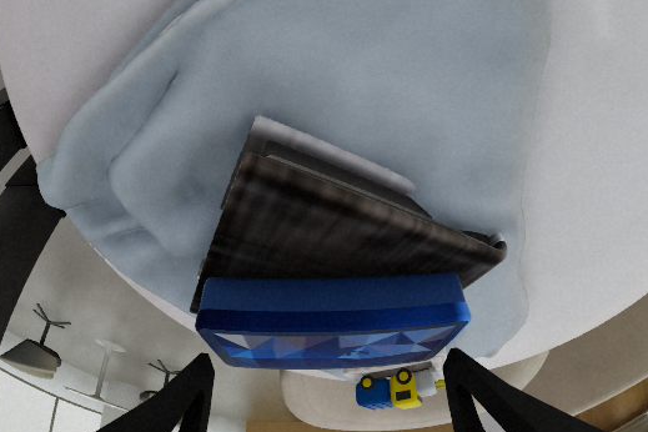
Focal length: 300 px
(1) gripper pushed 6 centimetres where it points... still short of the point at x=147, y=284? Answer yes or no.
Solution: no
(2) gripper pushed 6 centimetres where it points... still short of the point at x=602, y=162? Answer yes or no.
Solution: no
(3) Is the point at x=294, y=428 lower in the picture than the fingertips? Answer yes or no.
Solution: yes
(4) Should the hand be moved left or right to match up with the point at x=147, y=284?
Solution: left
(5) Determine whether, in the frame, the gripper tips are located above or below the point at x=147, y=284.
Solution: below
